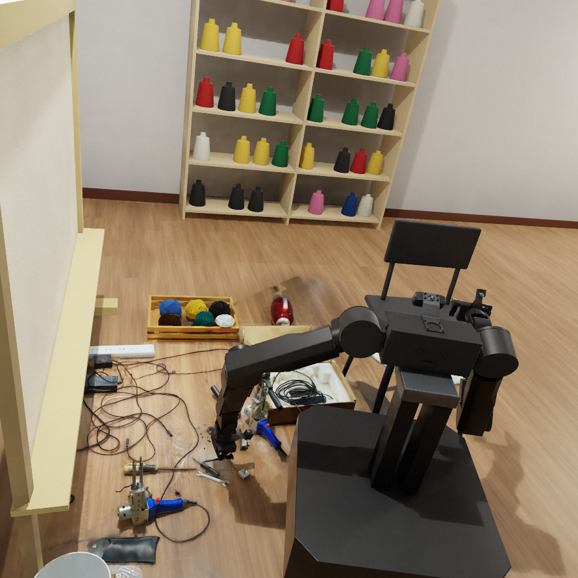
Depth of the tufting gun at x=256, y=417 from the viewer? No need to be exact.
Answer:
2.0 meters
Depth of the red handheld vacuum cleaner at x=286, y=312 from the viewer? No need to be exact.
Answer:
2.6 meters
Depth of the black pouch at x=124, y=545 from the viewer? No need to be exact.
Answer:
1.5 meters
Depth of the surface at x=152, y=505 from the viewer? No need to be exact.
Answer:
1.6 meters
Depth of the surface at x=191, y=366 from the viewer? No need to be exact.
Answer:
2.3 meters
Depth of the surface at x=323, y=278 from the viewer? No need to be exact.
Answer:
3.3 meters
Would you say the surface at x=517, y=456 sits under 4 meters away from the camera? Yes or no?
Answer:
Yes
